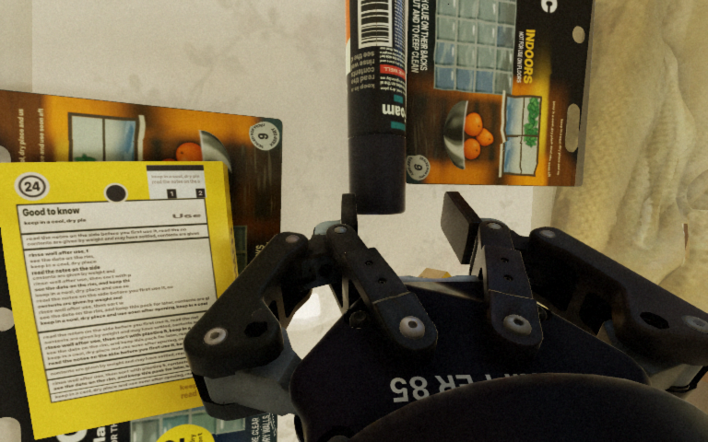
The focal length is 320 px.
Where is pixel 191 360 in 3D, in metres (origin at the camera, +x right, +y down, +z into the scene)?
(-0.039, 0.033, 0.076)

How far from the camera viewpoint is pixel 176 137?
151 millimetres

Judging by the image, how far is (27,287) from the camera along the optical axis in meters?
0.121

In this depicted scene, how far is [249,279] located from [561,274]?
0.379 feet

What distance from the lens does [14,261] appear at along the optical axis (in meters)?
0.119

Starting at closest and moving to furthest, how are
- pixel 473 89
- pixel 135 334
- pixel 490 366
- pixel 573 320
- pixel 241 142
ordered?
pixel 490 366, pixel 573 320, pixel 135 334, pixel 241 142, pixel 473 89

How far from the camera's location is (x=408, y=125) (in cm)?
18.6

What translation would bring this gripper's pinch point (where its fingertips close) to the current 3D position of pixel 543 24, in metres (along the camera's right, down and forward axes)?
(0.096, -0.118, 0.026)

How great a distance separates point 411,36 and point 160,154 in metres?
0.149

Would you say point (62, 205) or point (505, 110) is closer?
point (62, 205)

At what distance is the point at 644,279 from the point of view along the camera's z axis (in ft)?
0.315

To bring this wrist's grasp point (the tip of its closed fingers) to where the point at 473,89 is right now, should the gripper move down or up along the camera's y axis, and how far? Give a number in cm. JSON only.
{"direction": "up", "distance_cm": 7.3}

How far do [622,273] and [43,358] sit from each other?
0.211 metres

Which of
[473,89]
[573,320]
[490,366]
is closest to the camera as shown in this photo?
[490,366]

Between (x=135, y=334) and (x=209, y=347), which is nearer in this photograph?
(x=209, y=347)

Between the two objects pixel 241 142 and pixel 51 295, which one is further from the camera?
pixel 241 142

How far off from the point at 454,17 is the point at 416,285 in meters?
0.170

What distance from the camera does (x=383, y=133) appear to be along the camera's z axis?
0.171 metres

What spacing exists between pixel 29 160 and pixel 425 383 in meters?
0.181

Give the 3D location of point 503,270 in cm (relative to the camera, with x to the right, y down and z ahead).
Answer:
(4.5, 1.5, 9.4)

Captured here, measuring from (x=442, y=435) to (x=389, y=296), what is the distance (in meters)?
0.048

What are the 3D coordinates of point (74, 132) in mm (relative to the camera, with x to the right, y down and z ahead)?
(-124, -40, 140)

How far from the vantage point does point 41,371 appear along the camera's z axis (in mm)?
125

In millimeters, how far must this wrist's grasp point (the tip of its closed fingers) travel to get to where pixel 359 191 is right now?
24

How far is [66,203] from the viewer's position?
4.84 inches

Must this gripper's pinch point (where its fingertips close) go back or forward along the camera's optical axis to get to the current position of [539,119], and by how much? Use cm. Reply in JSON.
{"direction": "forward", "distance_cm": 3.2}

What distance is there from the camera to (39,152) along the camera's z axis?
137mm
